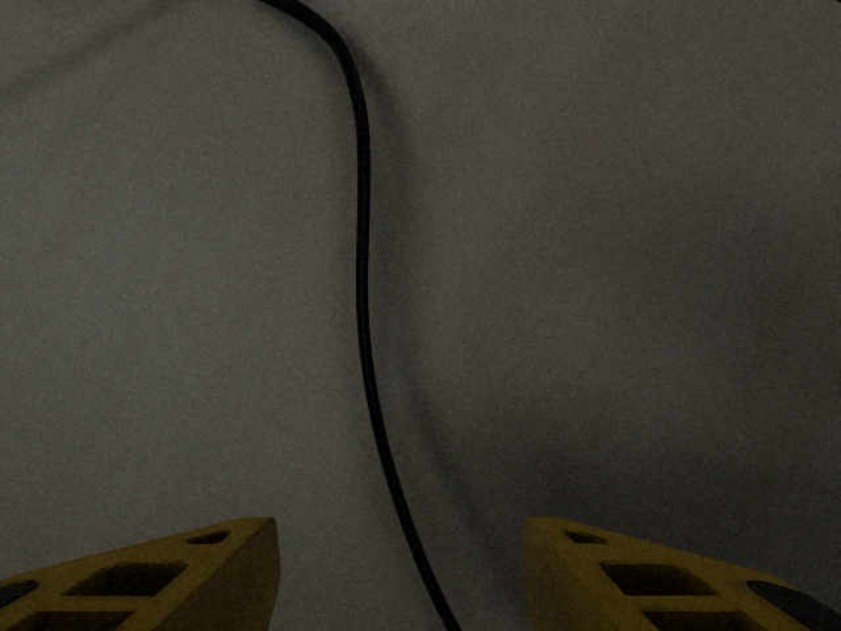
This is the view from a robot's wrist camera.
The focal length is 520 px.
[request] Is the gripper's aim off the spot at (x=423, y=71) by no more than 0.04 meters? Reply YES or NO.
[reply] NO
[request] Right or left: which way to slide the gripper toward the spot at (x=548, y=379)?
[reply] right
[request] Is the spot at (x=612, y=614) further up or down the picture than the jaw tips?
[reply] down
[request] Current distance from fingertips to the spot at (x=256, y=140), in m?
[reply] approx. 0.13 meters
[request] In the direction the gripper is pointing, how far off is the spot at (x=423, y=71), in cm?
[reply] approx. 10 centimeters
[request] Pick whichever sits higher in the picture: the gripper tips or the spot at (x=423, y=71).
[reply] the spot at (x=423, y=71)
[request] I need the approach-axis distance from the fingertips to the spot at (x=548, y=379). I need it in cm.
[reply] approx. 7 centimeters
